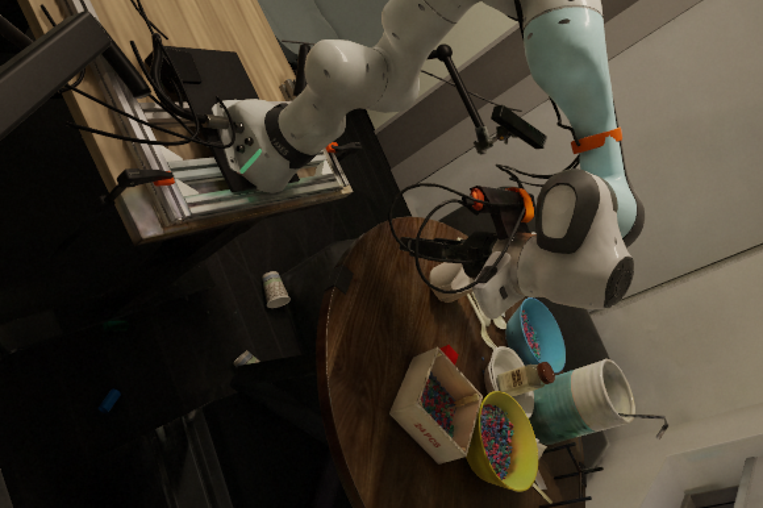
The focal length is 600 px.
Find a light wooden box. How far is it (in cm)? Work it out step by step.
Location: (468, 406)
Edge pixels: (406, 372), (470, 440)
Size in the image = sqrt((470 - 406)**2 + (440 - 372)**2) = 93 px
Physical size ~ 15.5 cm
Distance = focal length * physical size / size in the image = 600 * 15.5 / 93 = 100.0 cm
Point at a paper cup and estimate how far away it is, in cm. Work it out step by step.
Location: (280, 299)
Edge pixels: (272, 271), (279, 306)
Size in the image = sqrt((279 - 272)**2 + (306 - 271)**2) = 36 px
Physical size ~ 13.6 cm
Distance = focal length * physical size / size in the image = 600 * 13.6 / 36 = 226.7 cm
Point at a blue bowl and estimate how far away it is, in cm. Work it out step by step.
Location: (542, 317)
Edge pixels: (514, 312), (562, 369)
Size in the image = sqrt((562 - 514)**2 + (369 - 312)**2) = 75 px
Physical size ~ 17.3 cm
Distance = focal length * physical size / size in the image = 600 * 17.3 / 75 = 138.4 cm
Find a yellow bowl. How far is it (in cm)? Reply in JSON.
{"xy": [478, 459], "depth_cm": 102.6}
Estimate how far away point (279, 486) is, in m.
1.249
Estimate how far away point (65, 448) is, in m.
1.520
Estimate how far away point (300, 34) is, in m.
2.547
